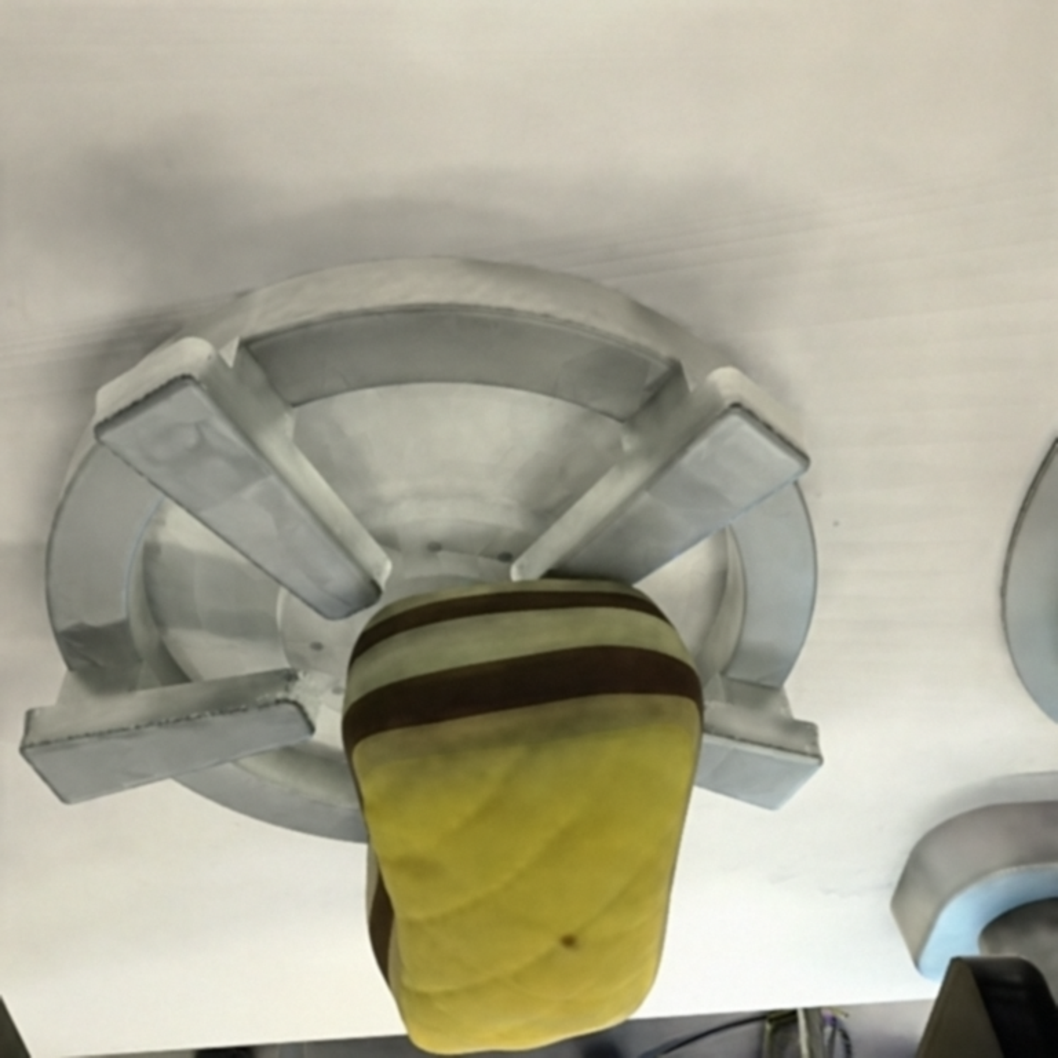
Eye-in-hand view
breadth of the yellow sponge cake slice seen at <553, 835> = 4 cm
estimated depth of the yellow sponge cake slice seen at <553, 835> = 14 cm
